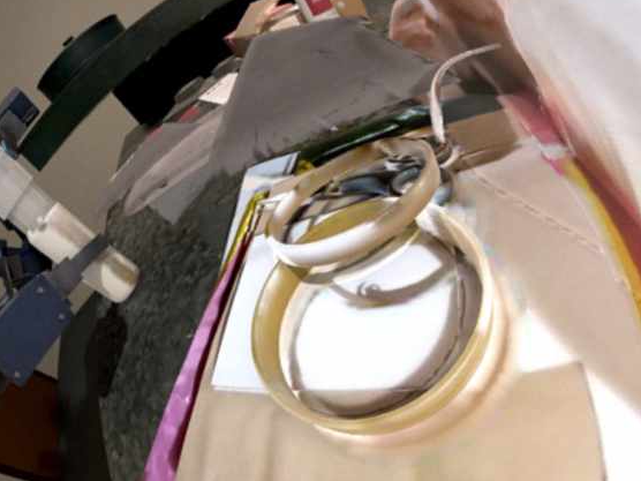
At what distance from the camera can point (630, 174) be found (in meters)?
0.071

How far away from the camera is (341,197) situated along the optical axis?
191mm

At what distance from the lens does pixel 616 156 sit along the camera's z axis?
7.5 centimetres

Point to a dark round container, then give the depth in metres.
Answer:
(73, 62), 0.461 metres

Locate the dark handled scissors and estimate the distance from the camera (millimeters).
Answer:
(375, 178), 169 millimeters

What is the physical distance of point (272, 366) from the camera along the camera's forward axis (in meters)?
0.122

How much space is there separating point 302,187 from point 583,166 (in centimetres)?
16.4

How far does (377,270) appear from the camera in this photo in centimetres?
13.9

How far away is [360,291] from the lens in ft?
0.447

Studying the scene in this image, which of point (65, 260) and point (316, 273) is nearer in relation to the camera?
point (316, 273)

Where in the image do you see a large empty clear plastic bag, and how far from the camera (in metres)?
[291, 87], 0.286 metres

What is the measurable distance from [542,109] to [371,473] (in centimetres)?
21.5

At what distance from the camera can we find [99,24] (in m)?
0.470

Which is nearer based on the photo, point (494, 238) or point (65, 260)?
point (494, 238)

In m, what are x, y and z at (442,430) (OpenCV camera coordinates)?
(0.039, 0.061, 0.082)

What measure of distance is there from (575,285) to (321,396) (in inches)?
4.17

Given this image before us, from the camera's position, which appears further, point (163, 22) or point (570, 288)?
point (163, 22)

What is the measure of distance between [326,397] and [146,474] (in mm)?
132

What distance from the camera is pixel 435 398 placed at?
0.075 m

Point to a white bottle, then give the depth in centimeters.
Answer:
(31, 219), 20.2 centimeters

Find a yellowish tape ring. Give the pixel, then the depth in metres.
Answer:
(422, 406), 0.075 metres

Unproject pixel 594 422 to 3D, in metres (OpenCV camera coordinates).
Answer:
(0.080, 0.054, 0.055)
